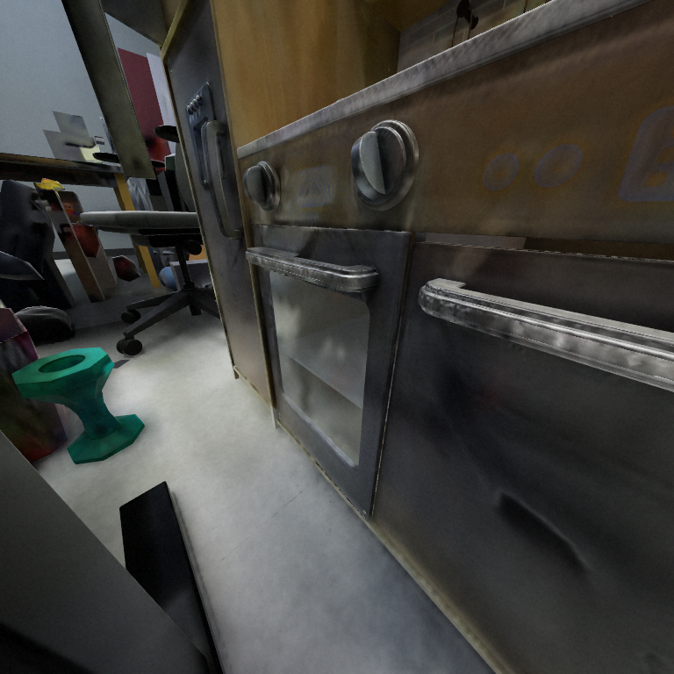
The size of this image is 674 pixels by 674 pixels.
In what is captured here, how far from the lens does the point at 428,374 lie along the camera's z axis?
218mm

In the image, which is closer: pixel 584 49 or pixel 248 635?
pixel 584 49

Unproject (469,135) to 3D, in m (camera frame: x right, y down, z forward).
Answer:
(0.081, -0.123, 0.142)

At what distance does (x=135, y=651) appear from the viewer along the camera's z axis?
127mm

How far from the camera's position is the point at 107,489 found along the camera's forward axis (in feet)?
1.495

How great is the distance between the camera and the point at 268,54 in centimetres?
32.6

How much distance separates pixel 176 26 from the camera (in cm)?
35.8

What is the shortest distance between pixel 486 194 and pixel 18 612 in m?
0.270

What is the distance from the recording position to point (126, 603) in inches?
5.51

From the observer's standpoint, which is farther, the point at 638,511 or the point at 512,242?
the point at 512,242

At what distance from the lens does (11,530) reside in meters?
0.083

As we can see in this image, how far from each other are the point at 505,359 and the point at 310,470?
1.507 ft

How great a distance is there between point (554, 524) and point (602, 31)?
0.286 metres

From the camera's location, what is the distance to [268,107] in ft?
1.135

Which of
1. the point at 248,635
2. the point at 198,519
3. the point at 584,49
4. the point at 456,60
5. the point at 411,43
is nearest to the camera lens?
the point at 584,49

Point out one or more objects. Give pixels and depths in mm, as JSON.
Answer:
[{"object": "chair", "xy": [154, 224], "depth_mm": 740}, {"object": "oven knob", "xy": [383, 150], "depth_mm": 170}, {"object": "oven door", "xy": [323, 291], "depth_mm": 305}, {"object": "green spool-shaped stand", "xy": [73, 368], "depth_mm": 448}]

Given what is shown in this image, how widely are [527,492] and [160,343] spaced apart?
47.42 inches

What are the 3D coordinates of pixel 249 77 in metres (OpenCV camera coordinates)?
(-0.120, -0.357, 0.320)
